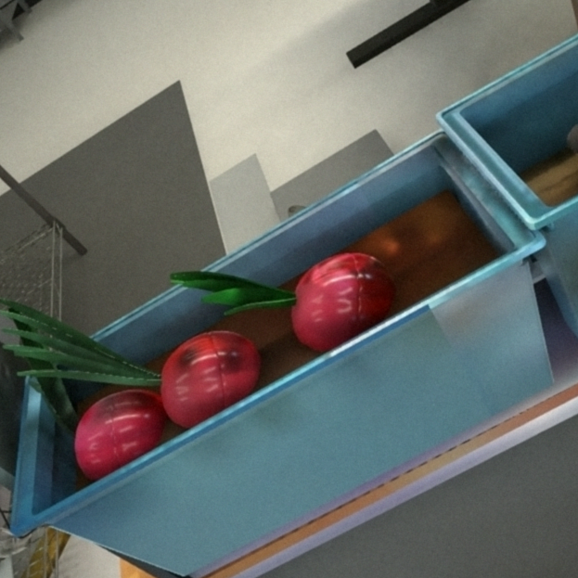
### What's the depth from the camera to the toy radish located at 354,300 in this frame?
Roughly 12.5 inches from the viewpoint.

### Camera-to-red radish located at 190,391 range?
Its depth is about 12.9 inches.

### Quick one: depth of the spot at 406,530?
Around 19.7 inches.

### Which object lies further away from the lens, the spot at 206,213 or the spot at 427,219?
The more distant is the spot at 206,213.

